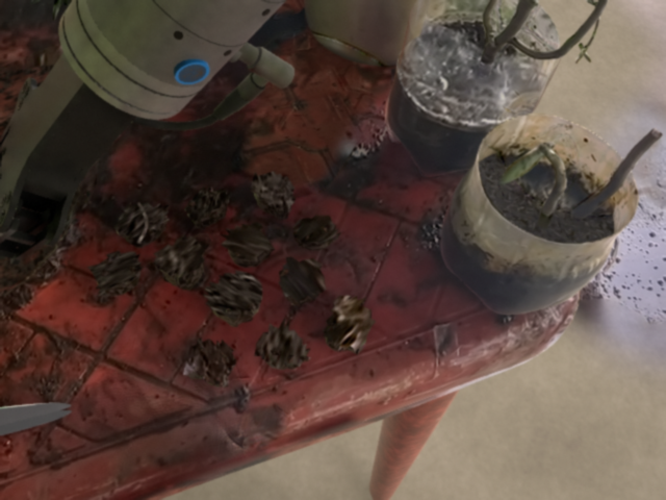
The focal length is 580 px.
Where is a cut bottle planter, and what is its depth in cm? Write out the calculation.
Position in the image: (510, 216)
Opposite edges: (486, 306), (586, 128)
Apparent size = sqrt((586 - 486)^2 + (306 - 128)^2) = 204 px
Real size: about 13.0 cm
Distance from the camera = focal length * real size / apparent size = 580 * 13.0 / 204 = 37.0 cm
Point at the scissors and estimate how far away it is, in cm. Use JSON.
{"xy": [8, 418], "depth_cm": 34.7}
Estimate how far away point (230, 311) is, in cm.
37.3
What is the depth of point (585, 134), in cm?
37.3
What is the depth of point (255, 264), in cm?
41.2
